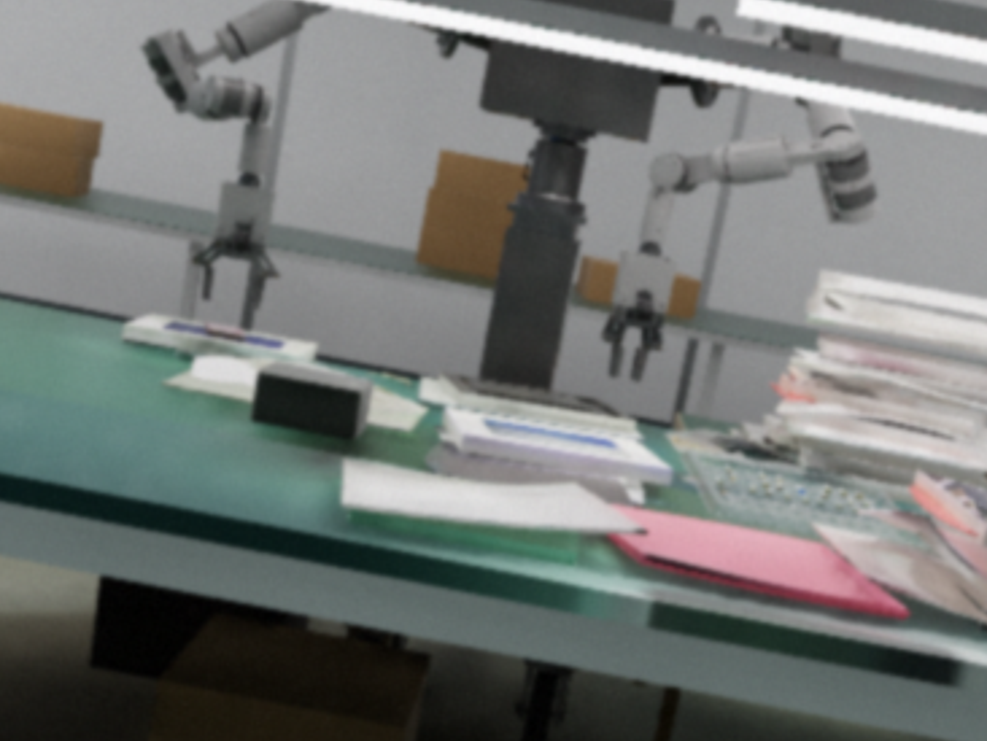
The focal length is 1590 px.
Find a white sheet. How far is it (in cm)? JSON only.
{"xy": [408, 486], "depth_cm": 183.2}
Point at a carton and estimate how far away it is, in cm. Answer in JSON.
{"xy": [341, 731], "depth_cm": 251.2}
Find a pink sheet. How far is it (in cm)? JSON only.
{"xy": [694, 553], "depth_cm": 179.1}
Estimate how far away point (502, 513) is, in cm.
174.9
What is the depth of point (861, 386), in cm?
294.7
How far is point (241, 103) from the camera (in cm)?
264.6
